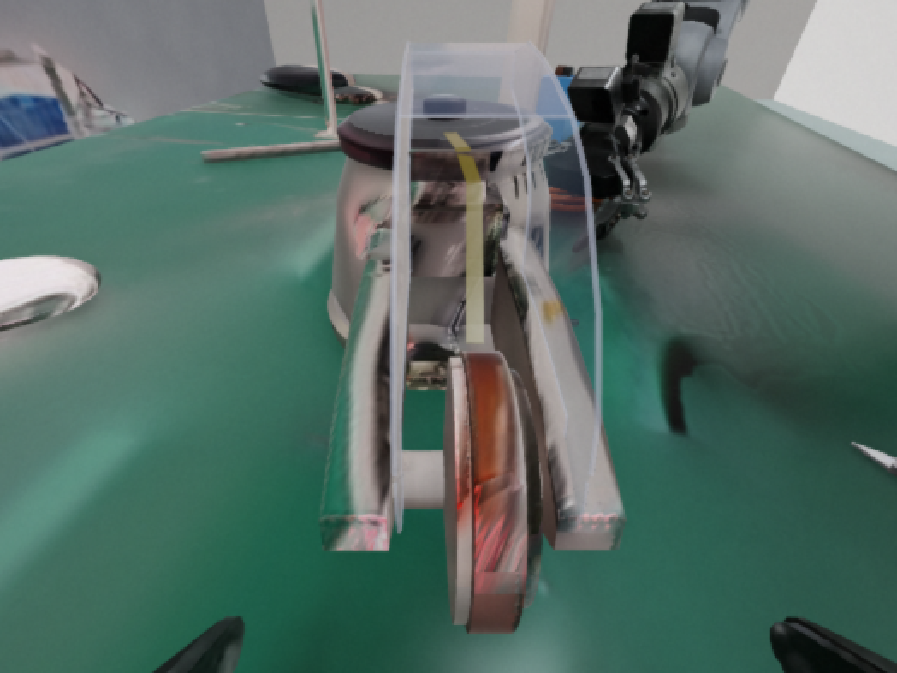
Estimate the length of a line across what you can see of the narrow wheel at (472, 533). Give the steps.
True size ~ 7.4 cm
Endpoints: (472, 351), (472, 633)
Apparent size = 633 - 351 = 282 px
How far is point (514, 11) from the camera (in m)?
0.601
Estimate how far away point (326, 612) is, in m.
0.170
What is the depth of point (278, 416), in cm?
25.0
